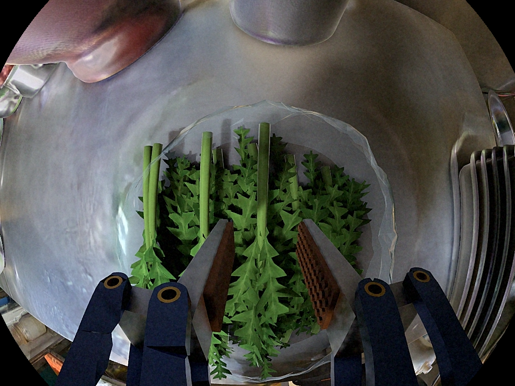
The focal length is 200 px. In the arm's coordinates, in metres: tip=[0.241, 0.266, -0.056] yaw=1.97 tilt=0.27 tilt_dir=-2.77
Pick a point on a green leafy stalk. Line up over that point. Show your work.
Green leafy stalk: pixel (255, 290)
Going straight down, the gripper lands at: (263, 228)
Offset right in the picture ≈ -0.005 m
Offset up in the picture ≈ -0.046 m
Picture right, in the arm's axes = (cos(yaw), sin(yaw)) = (cos(1.97), sin(1.97)) = (-0.389, 0.921)
Picture up, in the arm's axes = (-sin(yaw), cos(yaw)) = (-0.921, -0.389)
Move = offset right × picture right + offset up × picture up = -0.005 × (-0.389, 0.921) + (-0.046) × (-0.921, -0.389) = (0.044, 0.013) m
Goal = tip + move = (0.241, 0.266) + (0.044, 0.013) = (0.285, 0.279) m
Length of the move = √(0.044² + 0.013²) = 0.046 m
Lined up to begin with (within 0.02 m)? 0.046 ≥ 0.02, so no
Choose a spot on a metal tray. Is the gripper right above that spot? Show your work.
Metal tray: pixel (479, 181)
Going straight down, the gripper lands at: (263, 228)
Offset right in the picture ≈ 0.272 m
Offset up in the picture ≈ 0.040 m
Picture right, in the arm's axes = (cos(yaw), sin(yaw)) = (cos(1.97), sin(1.97)) = (-0.389, 0.921)
Picture up, in the arm's axes = (-sin(yaw), cos(yaw)) = (-0.921, -0.389)
Move = offset right × picture right + offset up × picture up = 0.272 × (-0.389, 0.921) + 0.040 × (-0.921, -0.389) = (-0.143, 0.235) m
Goal = tip + move = (0.241, 0.266) + (-0.143, 0.235) = (0.098, 0.501) m
Length of the move = √((-0.143)² + 0.235²) = 0.275 m
Lined up (within 0.02 m)? 0.275 ≥ 0.02, so no
